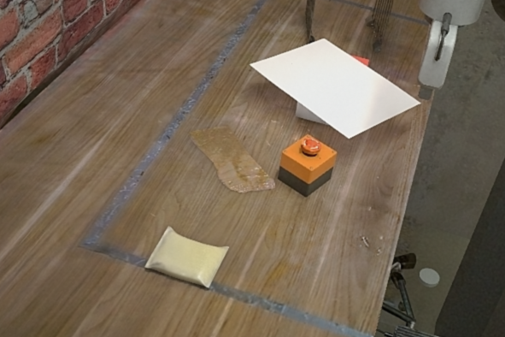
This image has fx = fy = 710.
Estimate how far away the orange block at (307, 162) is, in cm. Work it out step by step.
Real size ≈ 9.9 cm
Opposite edges: (291, 188), (321, 142)
Size in pixels = √((321 - 291)² + (188 - 142)²) = 55 px
Depth = focal length × real size / size in pixels = 710 × 9.9 / 55 = 127.8 cm
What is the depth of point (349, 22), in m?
1.815
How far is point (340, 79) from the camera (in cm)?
144.0
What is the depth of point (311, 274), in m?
1.127
